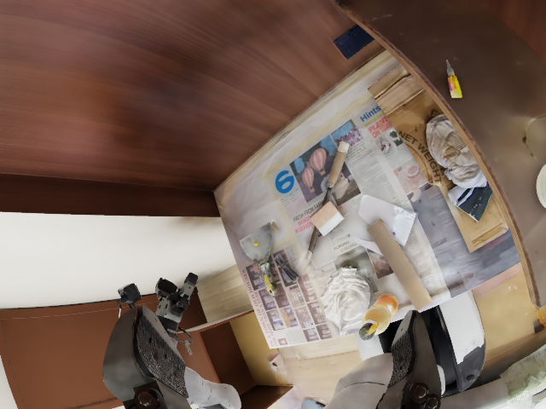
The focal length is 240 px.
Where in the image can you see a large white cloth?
[343,304]

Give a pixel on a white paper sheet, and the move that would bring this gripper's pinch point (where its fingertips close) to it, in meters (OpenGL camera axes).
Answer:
(374, 207), offset (0.234, 0.043, -0.410)

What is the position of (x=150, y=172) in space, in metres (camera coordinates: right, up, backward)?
(-0.365, 0.095, -0.641)

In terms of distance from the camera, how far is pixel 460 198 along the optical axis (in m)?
0.385

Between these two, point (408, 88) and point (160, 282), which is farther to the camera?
point (160, 282)

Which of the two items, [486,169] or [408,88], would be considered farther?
[408,88]

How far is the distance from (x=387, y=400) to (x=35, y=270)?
47.23 inches

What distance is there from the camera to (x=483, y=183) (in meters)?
0.346

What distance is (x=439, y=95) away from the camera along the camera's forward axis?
244mm

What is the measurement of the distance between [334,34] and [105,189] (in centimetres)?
72.1

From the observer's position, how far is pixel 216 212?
0.860 m

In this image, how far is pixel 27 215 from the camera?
0.364 m

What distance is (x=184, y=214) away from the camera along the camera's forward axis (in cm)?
75.0

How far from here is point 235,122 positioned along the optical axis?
0.599 metres

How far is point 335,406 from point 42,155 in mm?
869

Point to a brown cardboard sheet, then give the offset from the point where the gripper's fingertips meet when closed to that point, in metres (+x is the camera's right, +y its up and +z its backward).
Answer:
(414, 118), offset (0.321, 0.250, -0.343)

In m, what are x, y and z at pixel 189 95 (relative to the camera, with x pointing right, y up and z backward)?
(-0.181, 0.237, -0.460)

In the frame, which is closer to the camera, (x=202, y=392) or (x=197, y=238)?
(x=202, y=392)

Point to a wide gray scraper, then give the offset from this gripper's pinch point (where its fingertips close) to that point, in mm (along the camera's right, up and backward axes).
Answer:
(259, 250), offset (-47, -96, -618)

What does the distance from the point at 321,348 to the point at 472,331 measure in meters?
1.057

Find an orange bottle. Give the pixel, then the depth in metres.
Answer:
(381, 315), 0.388 metres

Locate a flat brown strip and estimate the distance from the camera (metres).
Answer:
(399,260), 0.474 metres

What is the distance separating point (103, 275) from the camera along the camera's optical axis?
99.3 cm
